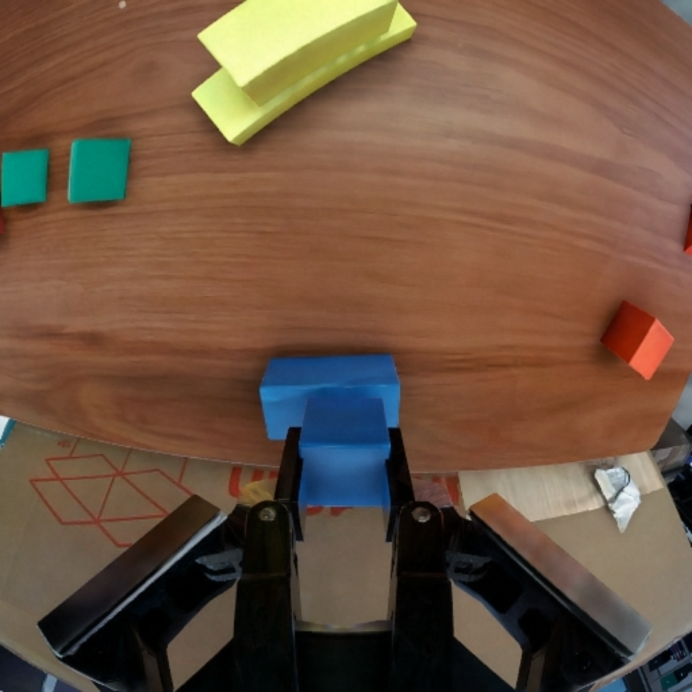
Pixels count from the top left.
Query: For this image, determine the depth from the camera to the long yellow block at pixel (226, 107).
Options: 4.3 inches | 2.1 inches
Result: 4.3 inches
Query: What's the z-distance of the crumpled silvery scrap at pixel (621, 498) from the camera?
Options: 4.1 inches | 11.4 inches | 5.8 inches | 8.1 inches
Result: 8.1 inches
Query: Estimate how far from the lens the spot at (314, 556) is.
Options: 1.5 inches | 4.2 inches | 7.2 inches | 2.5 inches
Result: 7.2 inches
